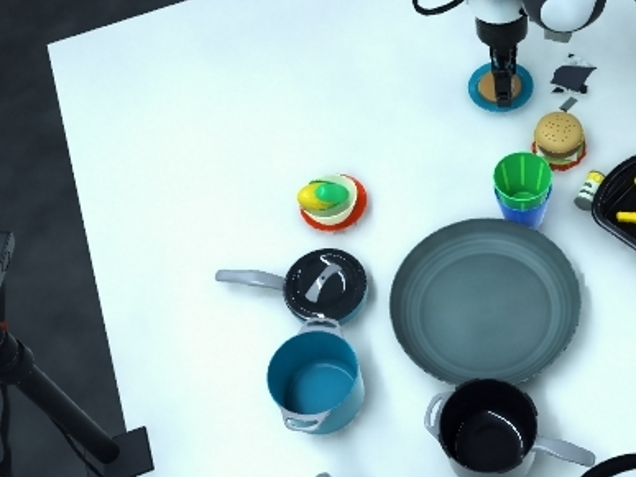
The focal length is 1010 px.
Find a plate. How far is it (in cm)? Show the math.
Location: (483, 280)
Edges: (389, 304), (581, 298)
Size in pixels = √((581 − 389)² + (304 − 298)²) = 192 px
Actual size ≈ 25.3 cm
Depth = focal length × actual size ÷ size in pixels = 1010 × 25.3 ÷ 192 = 133.1 cm
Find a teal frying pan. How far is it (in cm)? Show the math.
Location: (242, 277)
Edges: (217, 272), (284, 282)
Size in pixels = √((284 − 217)² + (282 − 272)²) = 68 px
Actual size ≈ 9.6 cm
Depth = focal length × actual size ÷ size in pixels = 1010 × 9.6 ÷ 68 = 142.6 cm
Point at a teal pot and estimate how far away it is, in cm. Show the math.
Location: (321, 389)
Edges: (294, 335), (339, 430)
Size in pixels = √((339 − 294)² + (430 − 335)²) = 105 px
Actual size ≈ 12.9 cm
Depth = focal length × actual size ÷ size in pixels = 1010 × 12.9 ÷ 105 = 124.1 cm
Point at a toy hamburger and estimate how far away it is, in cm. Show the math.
Location: (554, 125)
Edges: (535, 132), (583, 132)
Size in pixels = 583 − 535 = 48 px
Actual size ≈ 6.8 cm
Depth = focal length × actual size ÷ size in pixels = 1010 × 6.8 ÷ 48 = 143.1 cm
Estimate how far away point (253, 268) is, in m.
1.41
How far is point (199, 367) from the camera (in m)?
1.33
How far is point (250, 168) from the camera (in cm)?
150.8
